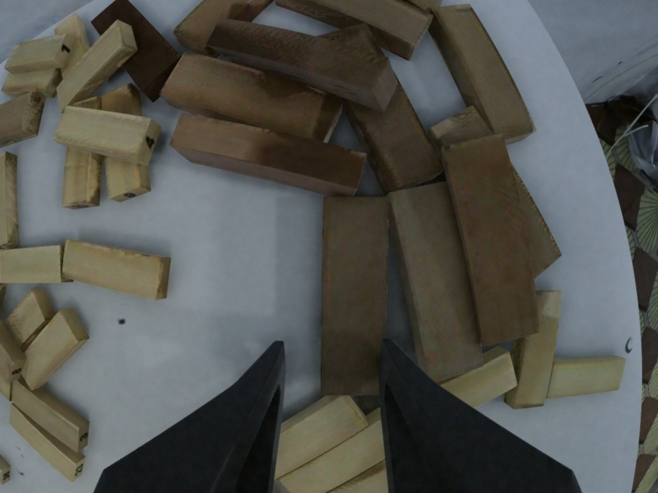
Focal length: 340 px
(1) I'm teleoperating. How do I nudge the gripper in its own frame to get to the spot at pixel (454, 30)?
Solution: It's 0.053 m to the right, 0.113 m up and 0.066 m forward in the gripper's frame.
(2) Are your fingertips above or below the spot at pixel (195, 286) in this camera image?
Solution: The fingertips appear below the spot at pixel (195, 286) in the camera image.
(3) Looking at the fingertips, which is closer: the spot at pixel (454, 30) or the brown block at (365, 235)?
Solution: The nearer one: the brown block at (365, 235).
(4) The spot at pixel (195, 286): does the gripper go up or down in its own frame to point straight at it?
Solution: In the gripper's frame, the vertical direction toward the spot at pixel (195, 286) is up.
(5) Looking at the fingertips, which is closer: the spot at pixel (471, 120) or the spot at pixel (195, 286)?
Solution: The nearer one: the spot at pixel (195, 286).
